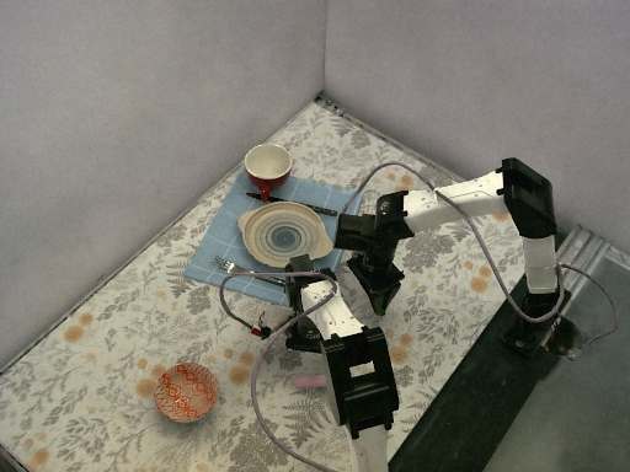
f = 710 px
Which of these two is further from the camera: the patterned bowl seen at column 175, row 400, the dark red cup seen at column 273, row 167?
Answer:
Of the patterned bowl seen at column 175, row 400 and the dark red cup seen at column 273, row 167, the more distant from the viewpoint is the dark red cup.
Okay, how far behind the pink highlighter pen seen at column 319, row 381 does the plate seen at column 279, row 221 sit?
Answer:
The depth of the plate seen at column 279, row 221 exceeds that of the pink highlighter pen seen at column 319, row 381 by 0.24 m.
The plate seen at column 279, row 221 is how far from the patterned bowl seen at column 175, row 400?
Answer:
The vector from the patterned bowl seen at column 175, row 400 to the plate seen at column 279, row 221 has a length of 0.48 m.
